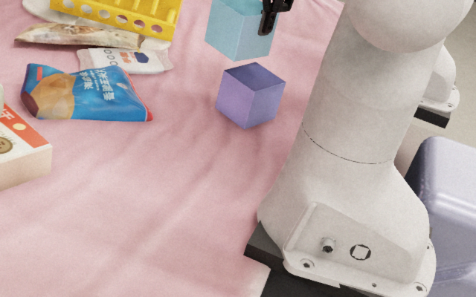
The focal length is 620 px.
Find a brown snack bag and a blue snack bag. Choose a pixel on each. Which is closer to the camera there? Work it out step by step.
Brown snack bag: pixel (33, 32), depth ≈ 98.6 cm
Blue snack bag: pixel (49, 102), depth ≈ 84.5 cm
Compare the depths: 84.5 < 98.6
Closer: blue snack bag
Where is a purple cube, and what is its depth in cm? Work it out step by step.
Pixel: (240, 85)
Opposite edges: (220, 86), (278, 104)
Span in the image = sqrt((278 - 220)^2 + (104 - 86)^2) = 61 px
Physical span ≈ 9.5 cm
Depth = focal length * physical span / span in the image = 620 * 9.5 / 61 = 96.6 cm
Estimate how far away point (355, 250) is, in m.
0.694
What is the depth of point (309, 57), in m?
1.202
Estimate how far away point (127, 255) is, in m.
0.680
